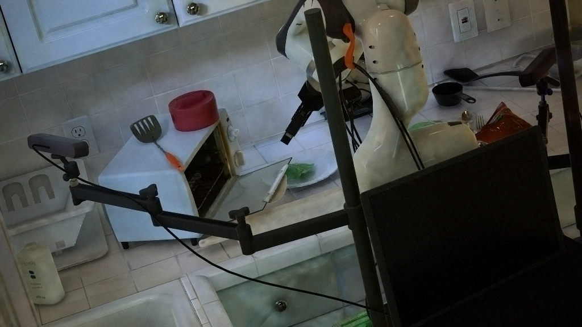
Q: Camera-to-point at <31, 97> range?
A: 303 cm
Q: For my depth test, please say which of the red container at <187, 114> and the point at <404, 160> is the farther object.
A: The red container at <187, 114>
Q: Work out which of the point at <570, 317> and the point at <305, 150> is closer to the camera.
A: The point at <570, 317>
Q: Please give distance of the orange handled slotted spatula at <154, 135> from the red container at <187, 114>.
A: 10 cm
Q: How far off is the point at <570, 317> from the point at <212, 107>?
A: 123 cm
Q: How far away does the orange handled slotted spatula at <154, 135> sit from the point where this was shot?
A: 290 cm
